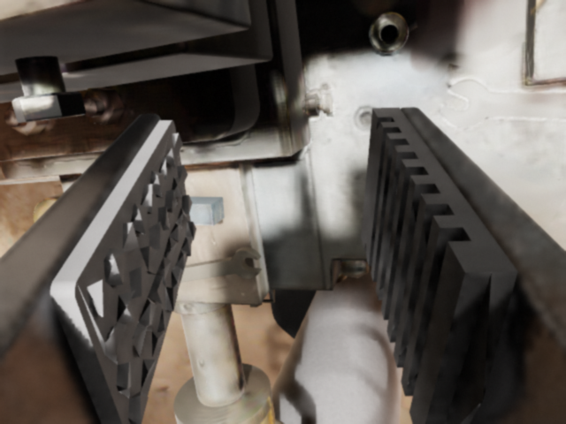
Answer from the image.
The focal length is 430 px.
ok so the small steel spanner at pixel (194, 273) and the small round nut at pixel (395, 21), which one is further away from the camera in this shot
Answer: the small steel spanner
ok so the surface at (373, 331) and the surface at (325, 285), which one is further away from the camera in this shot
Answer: the surface at (373, 331)
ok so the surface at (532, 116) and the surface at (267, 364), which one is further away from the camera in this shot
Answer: the surface at (267, 364)
